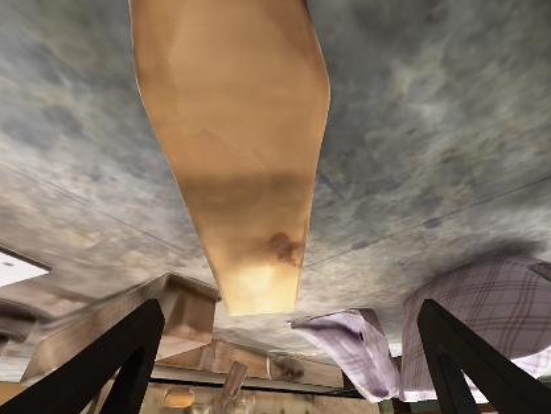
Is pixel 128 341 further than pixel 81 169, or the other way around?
pixel 81 169

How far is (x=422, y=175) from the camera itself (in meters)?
0.19

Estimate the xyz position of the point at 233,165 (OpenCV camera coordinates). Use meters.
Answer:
(-0.014, -0.015, 0.098)

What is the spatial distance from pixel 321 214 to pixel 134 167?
13.9 centimetres

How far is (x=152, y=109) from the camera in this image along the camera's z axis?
0.263 feet

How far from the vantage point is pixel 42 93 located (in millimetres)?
145

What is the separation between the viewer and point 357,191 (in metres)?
0.20

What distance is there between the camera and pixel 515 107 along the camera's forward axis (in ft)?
0.49

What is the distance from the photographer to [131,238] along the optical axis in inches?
9.78

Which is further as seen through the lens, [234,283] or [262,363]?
[262,363]

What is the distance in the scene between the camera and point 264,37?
0.07m

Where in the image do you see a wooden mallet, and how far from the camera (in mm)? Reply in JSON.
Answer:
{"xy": [218, 103], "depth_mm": 79}

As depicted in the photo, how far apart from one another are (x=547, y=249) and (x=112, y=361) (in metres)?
0.39

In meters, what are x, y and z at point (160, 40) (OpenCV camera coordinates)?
(-0.028, -0.042, 0.070)

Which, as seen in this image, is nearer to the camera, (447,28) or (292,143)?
(292,143)

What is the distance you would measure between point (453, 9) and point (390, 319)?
444 millimetres

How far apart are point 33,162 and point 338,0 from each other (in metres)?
0.20

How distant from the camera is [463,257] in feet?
0.94
